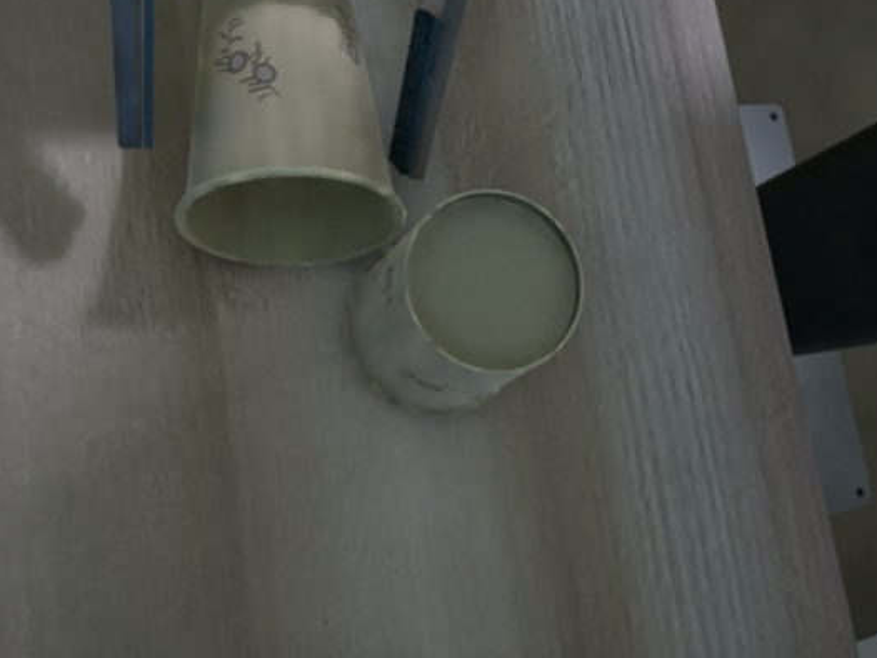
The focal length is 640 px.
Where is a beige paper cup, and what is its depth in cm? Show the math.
Position in the image: (272, 119)
Edge pixels: (191, 129), (380, 129)
Size in pixels = 380 − 191 = 189 px
True size ≈ 5.8 cm
Distance from the camera = focal length × true size ÷ size in pixels = 640 × 5.8 ÷ 189 = 19.6 cm
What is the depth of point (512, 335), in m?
0.183
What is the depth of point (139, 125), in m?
0.186
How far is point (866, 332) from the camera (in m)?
0.425
